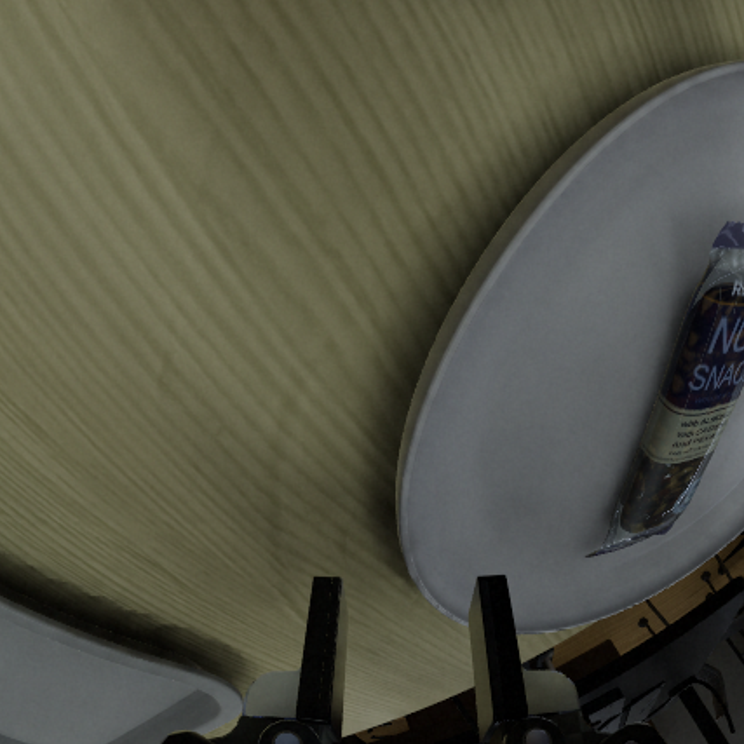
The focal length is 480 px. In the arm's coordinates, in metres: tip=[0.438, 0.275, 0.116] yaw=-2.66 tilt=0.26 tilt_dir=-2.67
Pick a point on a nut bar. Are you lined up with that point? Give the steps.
Nut bar: pixel (685, 429)
Where the gripper would land: (373, 487)
Gap right in the picture ≈ 0.105 m
Gap up in the picture ≈ 0.015 m
Picture right, in the arm's axes = (cos(yaw), sin(yaw)) = (cos(-2.66), sin(-2.66)) = (-0.886, -0.463)
Picture up, in the arm's axes = (-sin(yaw), cos(yaw)) = (0.463, -0.886)
Move = gap right × picture right + gap up × picture up = 0.105 × (-0.886, -0.463) + 0.015 × (0.463, -0.886) = (-0.086, -0.062) m
Target = tip + move = (0.438, 0.275) + (-0.086, -0.062) = (0.352, 0.213) m
Length of the move = √((-0.086)² + (-0.062)²) = 0.106 m
Lined up (within 0.02 m)? 0.106 ≥ 0.02, so no
